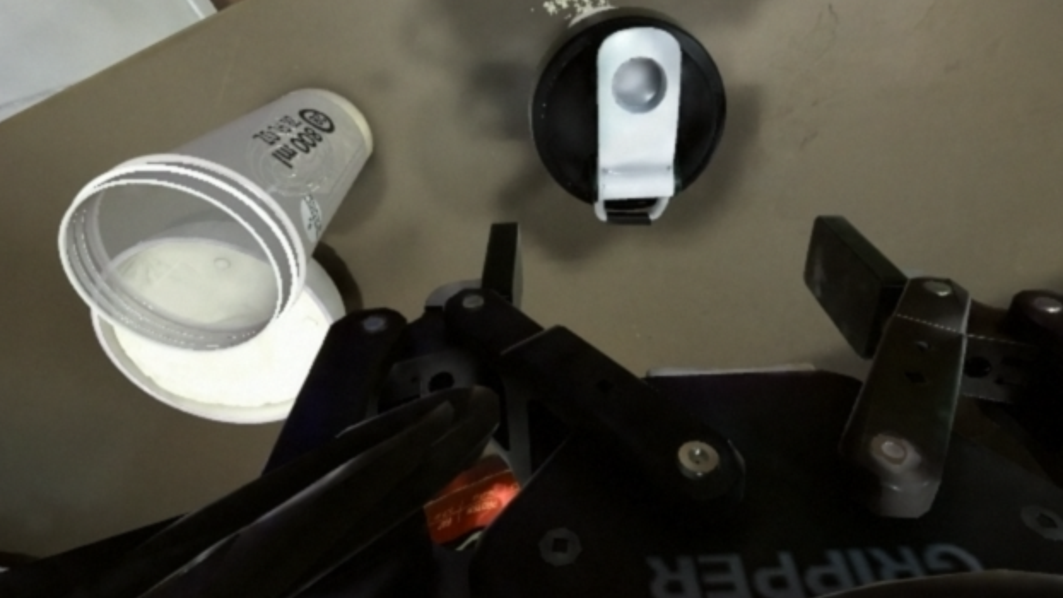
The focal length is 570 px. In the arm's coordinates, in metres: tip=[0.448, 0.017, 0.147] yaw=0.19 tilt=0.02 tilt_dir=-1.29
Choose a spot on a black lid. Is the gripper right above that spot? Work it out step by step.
Black lid: pixel (593, 122)
Where the gripper would land: (625, 138)
Error right in the picture ≈ -0.013 m
Error up in the picture ≈ 0.003 m
Picture right, in the arm's axes = (cos(yaw), sin(yaw)) = (cos(0.19), sin(0.19)) = (0.982, 0.189)
Picture up, in the arm's axes = (-sin(yaw), cos(yaw)) = (-0.189, 0.982)
Move = error right * picture right + error up * picture up = -0.013 * (0.982, 0.189) + 0.003 * (-0.189, 0.982) = (-0.013, 0.000) m
Target = tip + move = (0.448, 0.017) + (-0.013, 0.000) = (0.435, 0.017) m
Length of the move = sqrt((-0.013)^2 + 0.000^2) = 0.013 m
Lined up (within 0.02 m)? 0.013 < 0.02, so yes
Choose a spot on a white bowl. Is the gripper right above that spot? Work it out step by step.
White bowl: pixel (123, 359)
Where the gripper would land: (625, 138)
Error right in the picture ≈ -0.349 m
Error up in the picture ≈ -0.193 m
Picture right, in the arm's axes = (cos(yaw), sin(yaw)) = (cos(0.19), sin(0.19)) = (0.982, 0.189)
Picture up, in the arm's axes = (-sin(yaw), cos(yaw)) = (-0.189, 0.982)
Move = error right * picture right + error up * picture up = -0.349 * (0.982, 0.189) + (-0.193) * (-0.189, 0.982) = (-0.306, -0.255) m
Target = tip + move = (0.448, 0.017) + (-0.306, -0.255) = (0.142, -0.238) m
Length of the move = sqrt((-0.306)^2 + (-0.255)^2) = 0.398 m
Lined up (within 0.02 m)? 0.398 >= 0.02, so no
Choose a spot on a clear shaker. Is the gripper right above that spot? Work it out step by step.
Clear shaker: pixel (197, 253)
Where the gripper would land: (625, 138)
Error right in the picture ≈ -0.227 m
Error up in the picture ≈ -0.075 m
Picture right, in the arm's axes = (cos(yaw), sin(yaw)) = (cos(0.19), sin(0.19)) = (0.982, 0.189)
Picture up, in the arm's axes = (-sin(yaw), cos(yaw)) = (-0.189, 0.982)
Move = error right * picture right + error up * picture up = -0.227 * (0.982, 0.189) + (-0.075) * (-0.189, 0.982) = (-0.209, -0.117) m
Target = tip + move = (0.448, 0.017) + (-0.209, -0.117) = (0.239, -0.100) m
Length of the move = sqrt((-0.209)^2 + (-0.117)^2) = 0.240 m
Lined up (within 0.02 m)? 0.240 >= 0.02, so no
